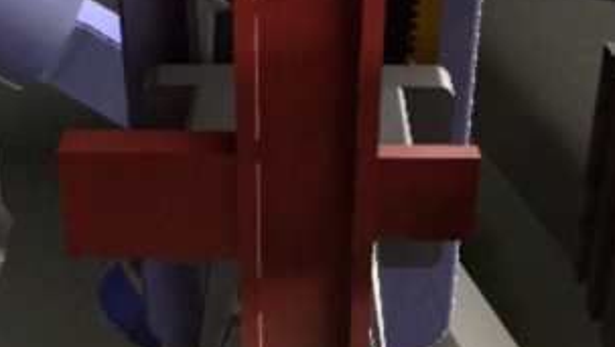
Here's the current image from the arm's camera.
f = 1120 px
Prompt: Distance of pixel (272, 11) from the lens in cm?
Response: I'd estimate 6.4 cm.

Prompt: What's the distance from my viewpoint to pixel (315, 153) in cm?
Response: I'd say 6.9 cm.

Prompt: Need depth of pixel (388, 165) from the camera. Report lengths in cm.
Response: Estimated at 6.8 cm.

